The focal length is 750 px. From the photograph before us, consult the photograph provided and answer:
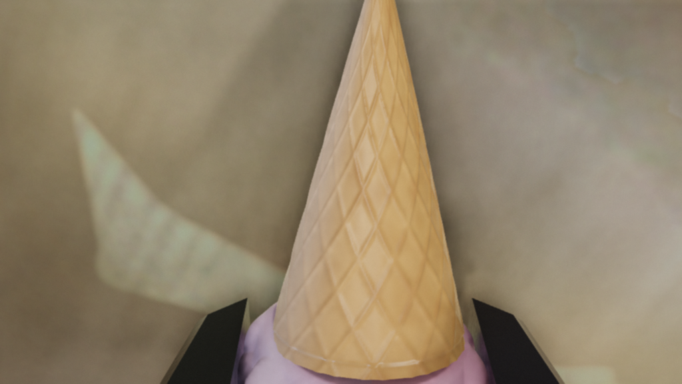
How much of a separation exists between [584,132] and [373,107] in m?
0.045

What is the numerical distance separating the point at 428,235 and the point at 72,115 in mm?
66

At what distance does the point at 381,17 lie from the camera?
10.9 cm

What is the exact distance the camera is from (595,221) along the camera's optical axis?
0.461 ft

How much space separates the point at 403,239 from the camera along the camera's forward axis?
0.356 feet

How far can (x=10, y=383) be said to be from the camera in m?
0.160

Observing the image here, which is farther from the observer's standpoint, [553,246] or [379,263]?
[553,246]

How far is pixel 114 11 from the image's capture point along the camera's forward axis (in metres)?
0.123

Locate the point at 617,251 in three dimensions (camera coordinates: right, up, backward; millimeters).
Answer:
(53, -11, -143)

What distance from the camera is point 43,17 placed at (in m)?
0.123

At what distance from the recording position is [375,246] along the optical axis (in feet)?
0.354

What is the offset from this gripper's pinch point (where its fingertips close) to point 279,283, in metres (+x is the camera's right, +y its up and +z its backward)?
(-0.016, 0.013, -0.001)

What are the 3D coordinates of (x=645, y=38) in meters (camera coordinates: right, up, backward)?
(0.051, 0.026, -0.124)

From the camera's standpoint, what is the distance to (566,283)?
5.78 inches

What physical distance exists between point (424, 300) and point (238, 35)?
0.053 meters

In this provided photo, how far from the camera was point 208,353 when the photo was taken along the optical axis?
0.408ft

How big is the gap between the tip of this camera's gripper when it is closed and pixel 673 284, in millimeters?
63

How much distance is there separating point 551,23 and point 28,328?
0.117 metres

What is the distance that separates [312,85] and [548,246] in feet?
0.180

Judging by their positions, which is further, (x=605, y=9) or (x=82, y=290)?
(x=82, y=290)

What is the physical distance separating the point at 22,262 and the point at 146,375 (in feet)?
0.115

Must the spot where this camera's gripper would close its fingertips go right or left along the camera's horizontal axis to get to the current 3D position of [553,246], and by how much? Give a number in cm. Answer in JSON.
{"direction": "right", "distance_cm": 3.7}

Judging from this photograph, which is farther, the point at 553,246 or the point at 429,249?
the point at 553,246

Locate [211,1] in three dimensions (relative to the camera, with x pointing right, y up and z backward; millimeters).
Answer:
(-21, 31, -122)
